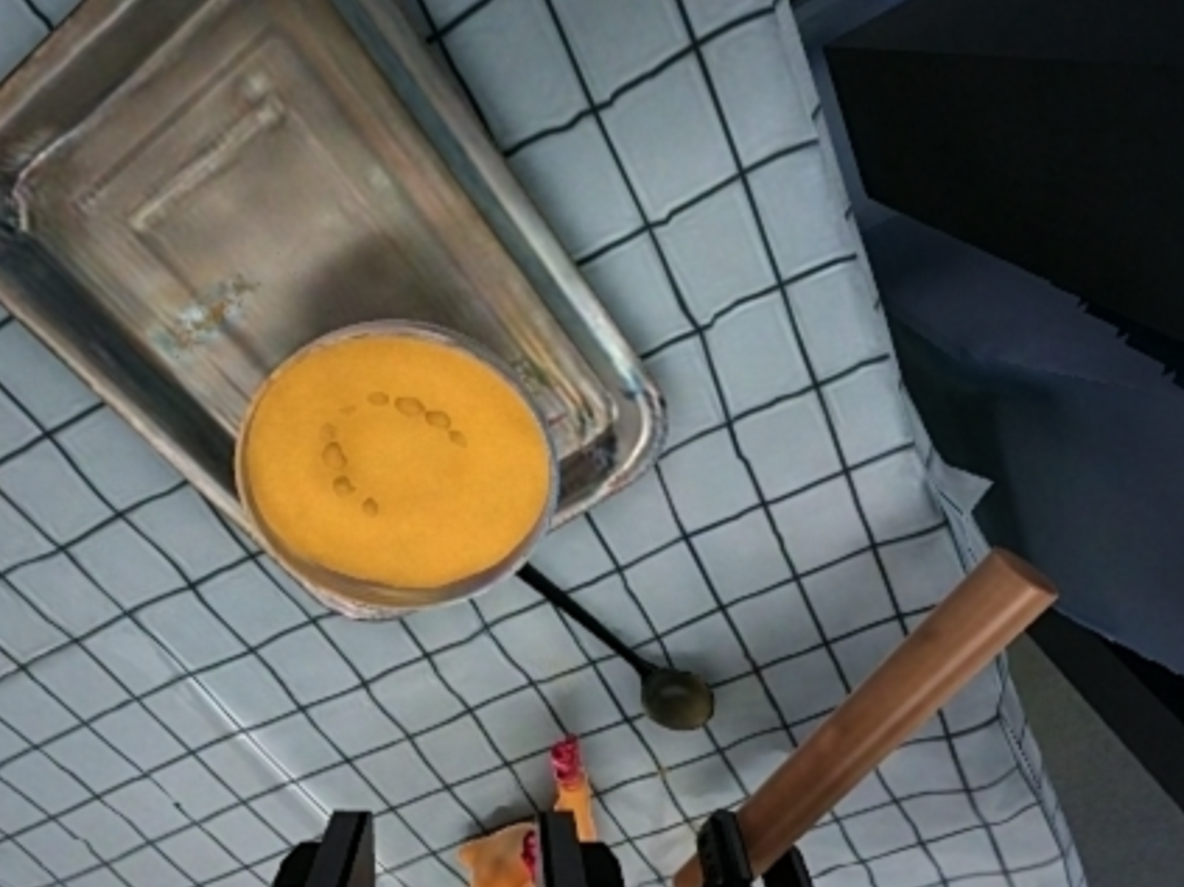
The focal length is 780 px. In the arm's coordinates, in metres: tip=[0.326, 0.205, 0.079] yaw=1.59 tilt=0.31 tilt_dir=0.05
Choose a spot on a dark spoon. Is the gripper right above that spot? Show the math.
Dark spoon: pixel (675, 703)
Where the gripper would land: (475, 439)
Gap right in the image ≈ 0.102 m
Gap up in the image ≈ -0.177 m
Image right, in the arm's axes = (cos(yaw), sin(yaw)) = (cos(1.59), sin(1.59)) = (-0.019, 1.000)
Image up, in the arm's axes = (-sin(yaw), cos(yaw)) = (-1.000, -0.019)
Move = gap right * image right + gap up * image up = 0.102 * (-0.019, 1.000) + (-0.177) * (-1.000, -0.019) = (0.175, 0.105) m
New position = tip + move = (0.326, 0.205) + (0.175, 0.105) = (0.501, 0.310) m
Distance to move = sqrt(0.175^2 + 0.105^2) = 0.204 m
Lined up (within 0.02 m)? 0.204 >= 0.02, so no
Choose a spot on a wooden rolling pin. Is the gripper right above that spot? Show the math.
Wooden rolling pin: pixel (961, 639)
Where the gripper would land: (475, 439)
Gap right in the image ≈ 0.192 m
Gap up in the image ≈ -0.078 m
Image right, in the arm's axes = (cos(yaw), sin(yaw)) = (cos(1.59), sin(1.59)) = (-0.019, 1.000)
Image up, in the arm's axes = (-sin(yaw), cos(yaw)) = (-1.000, -0.019)
Move = gap right * image right + gap up * image up = 0.192 * (-0.019, 1.000) + (-0.078) * (-1.000, -0.019) = (0.074, 0.193) m
New position = tip + move = (0.326, 0.205) + (0.074, 0.193) = (0.400, 0.398) m
Distance to move = sqrt(0.074^2 + 0.193^2) = 0.207 m
Lined up (within 0.02 m)? 0.207 >= 0.02, so no
